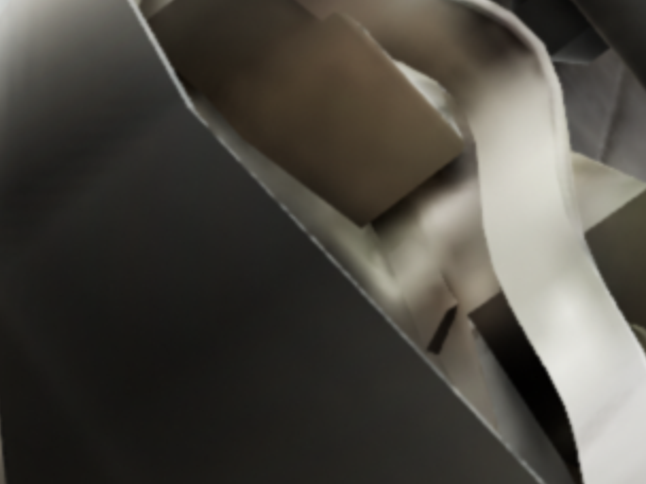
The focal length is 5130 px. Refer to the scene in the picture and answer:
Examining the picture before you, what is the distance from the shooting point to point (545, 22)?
5.647 ft

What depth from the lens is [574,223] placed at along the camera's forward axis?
1.10 metres

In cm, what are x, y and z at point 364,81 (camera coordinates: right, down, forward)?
(0.9, -3.5, 111.4)

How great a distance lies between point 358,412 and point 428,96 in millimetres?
185

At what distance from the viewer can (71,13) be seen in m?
1.01

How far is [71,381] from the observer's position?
0.97 m

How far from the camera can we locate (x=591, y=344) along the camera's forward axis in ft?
3.55

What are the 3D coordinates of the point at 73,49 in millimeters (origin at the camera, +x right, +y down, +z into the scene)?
(-49, -38, 1006)

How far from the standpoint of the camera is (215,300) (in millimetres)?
966

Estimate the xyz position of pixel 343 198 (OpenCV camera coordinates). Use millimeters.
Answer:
(4, -10, 1124)

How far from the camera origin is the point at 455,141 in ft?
3.67

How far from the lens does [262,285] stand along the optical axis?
0.96 m

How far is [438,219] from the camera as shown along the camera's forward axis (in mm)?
1122
